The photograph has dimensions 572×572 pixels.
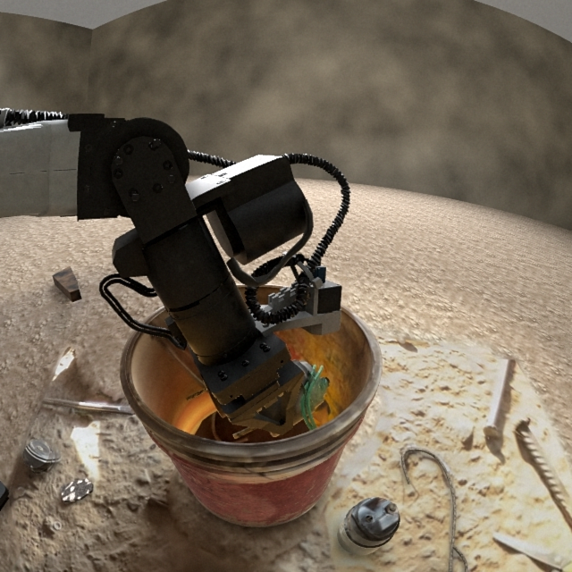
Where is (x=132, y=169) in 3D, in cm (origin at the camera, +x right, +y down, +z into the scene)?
(-7.9, -6.0, 13.0)

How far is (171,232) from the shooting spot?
18.0 centimetres

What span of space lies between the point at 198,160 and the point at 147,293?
0.364 ft

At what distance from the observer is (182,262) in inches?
7.08

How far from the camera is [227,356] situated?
21.4 cm

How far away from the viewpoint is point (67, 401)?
387 millimetres

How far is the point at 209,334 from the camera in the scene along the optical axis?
0.203 meters

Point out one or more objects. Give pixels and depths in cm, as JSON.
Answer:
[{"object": "metal cylinder", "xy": [356, 539], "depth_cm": 22.0}, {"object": "dark brown block", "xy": [69, 284], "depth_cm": 72.1}]

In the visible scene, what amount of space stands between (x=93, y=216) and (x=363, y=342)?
0.250 meters

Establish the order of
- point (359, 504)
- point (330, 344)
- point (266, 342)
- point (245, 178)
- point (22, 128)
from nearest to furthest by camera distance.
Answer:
1. point (22, 128)
2. point (245, 178)
3. point (266, 342)
4. point (359, 504)
5. point (330, 344)

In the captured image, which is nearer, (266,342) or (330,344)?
(266,342)

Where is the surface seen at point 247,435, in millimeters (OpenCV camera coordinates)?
(-50, 193, 345)

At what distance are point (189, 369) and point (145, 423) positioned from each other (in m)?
0.185

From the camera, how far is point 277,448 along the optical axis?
16.3cm

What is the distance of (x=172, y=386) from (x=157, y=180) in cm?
27.1

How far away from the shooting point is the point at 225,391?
193 millimetres

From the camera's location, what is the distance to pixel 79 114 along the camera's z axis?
4.15 inches

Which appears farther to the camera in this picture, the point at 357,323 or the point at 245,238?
the point at 357,323
